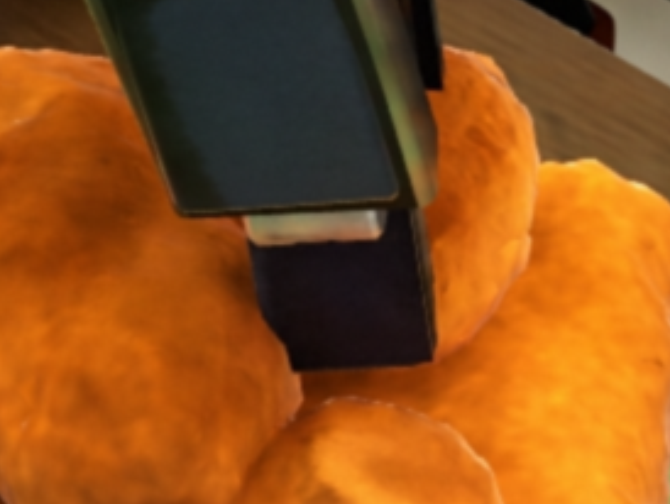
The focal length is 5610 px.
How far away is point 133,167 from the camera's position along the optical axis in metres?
0.72

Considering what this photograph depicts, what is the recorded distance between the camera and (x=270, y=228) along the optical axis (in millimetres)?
677

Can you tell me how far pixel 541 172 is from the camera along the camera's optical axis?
754mm

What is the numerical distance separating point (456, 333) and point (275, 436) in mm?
29

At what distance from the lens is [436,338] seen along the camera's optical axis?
704 millimetres

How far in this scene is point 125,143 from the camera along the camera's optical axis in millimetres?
721

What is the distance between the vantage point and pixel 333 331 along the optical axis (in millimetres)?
702

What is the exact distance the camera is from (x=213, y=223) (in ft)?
2.35

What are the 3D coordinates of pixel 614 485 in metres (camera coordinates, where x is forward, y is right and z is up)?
(0.708, 0.035, -0.029)

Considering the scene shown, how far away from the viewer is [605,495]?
27.74 inches

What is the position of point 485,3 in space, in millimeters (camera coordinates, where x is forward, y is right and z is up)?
(924, 25, 41)

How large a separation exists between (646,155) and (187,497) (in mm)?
215

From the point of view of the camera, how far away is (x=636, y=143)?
2.915ft

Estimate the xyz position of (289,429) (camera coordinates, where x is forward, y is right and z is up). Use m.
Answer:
(0.696, -0.006, -0.022)
